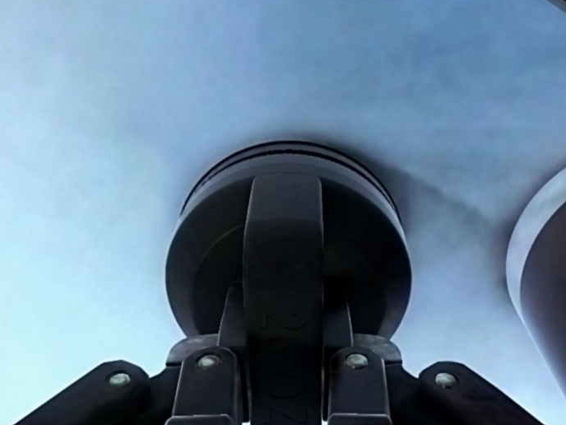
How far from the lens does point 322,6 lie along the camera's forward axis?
193mm

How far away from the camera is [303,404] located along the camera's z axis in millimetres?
164

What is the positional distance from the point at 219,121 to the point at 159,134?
21 millimetres

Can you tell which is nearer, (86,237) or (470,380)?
(470,380)

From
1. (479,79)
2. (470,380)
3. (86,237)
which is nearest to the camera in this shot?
(470,380)

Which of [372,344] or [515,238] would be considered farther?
[515,238]

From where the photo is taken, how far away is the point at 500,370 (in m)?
0.246

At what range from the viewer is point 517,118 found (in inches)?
8.07

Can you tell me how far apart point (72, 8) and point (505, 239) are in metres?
0.163

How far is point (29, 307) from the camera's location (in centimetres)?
24.0

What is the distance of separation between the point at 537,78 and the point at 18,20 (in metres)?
0.163

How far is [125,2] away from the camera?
0.636 ft

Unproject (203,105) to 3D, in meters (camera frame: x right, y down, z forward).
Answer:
(-0.026, -0.035, 0.206)

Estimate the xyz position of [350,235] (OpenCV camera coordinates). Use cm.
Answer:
(1.9, 0.6, 17.6)

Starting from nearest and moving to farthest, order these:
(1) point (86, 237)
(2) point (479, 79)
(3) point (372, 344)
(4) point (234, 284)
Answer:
(3) point (372, 344)
(4) point (234, 284)
(2) point (479, 79)
(1) point (86, 237)

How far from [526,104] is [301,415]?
4.77 inches

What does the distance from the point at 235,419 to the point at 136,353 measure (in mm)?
128

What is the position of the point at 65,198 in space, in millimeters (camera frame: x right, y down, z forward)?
(-75, -5, 221)

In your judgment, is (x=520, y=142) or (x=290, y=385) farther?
(x=520, y=142)

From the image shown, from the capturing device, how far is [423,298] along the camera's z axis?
23.4 cm

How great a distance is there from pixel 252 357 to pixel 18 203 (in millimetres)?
113

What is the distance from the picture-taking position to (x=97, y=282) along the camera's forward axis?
0.234m

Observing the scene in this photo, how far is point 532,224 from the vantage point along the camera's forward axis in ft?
0.676
